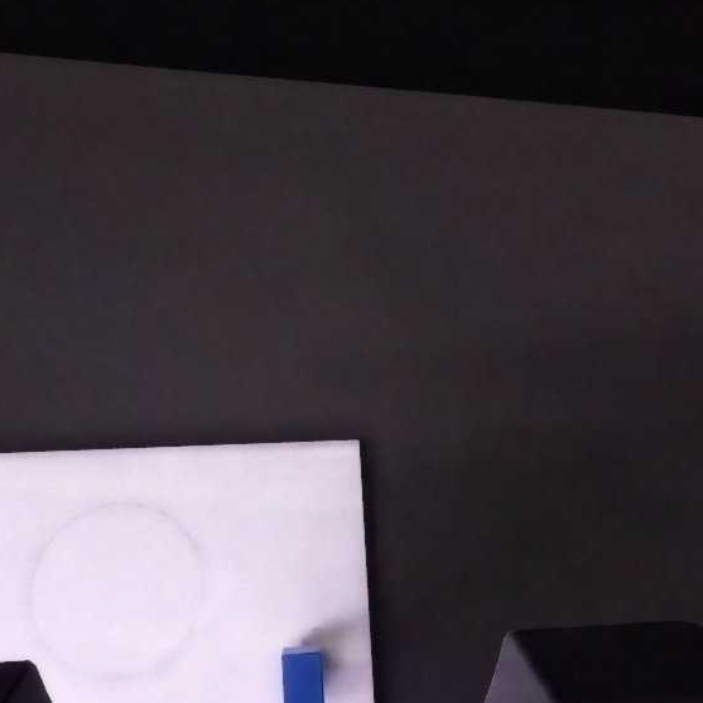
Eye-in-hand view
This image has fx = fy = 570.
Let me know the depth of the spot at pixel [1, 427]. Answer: Approx. 20.9 centimetres.
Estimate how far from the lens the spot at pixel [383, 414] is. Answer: Approx. 22.5 centimetres.
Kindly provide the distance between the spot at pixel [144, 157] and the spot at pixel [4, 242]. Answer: Approx. 6.9 centimetres.
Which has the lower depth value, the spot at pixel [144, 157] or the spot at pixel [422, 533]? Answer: The spot at pixel [422, 533].
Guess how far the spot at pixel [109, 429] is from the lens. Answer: Approx. 21.2 centimetres.
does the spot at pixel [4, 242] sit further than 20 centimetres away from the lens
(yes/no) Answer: Yes.
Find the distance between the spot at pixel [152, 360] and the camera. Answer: Approx. 22.4 centimetres.
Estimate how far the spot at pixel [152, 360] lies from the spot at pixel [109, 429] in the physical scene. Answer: Approx. 3.2 centimetres.
